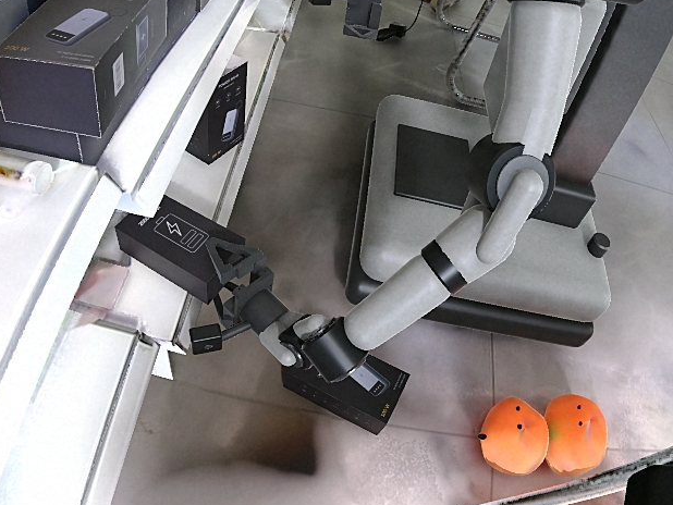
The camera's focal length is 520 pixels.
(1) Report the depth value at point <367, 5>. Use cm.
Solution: Roughly 93.2 cm from the viewpoint.
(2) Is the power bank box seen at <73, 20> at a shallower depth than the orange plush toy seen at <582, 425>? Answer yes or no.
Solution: yes
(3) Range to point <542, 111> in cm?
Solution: 48.8 cm from the camera.
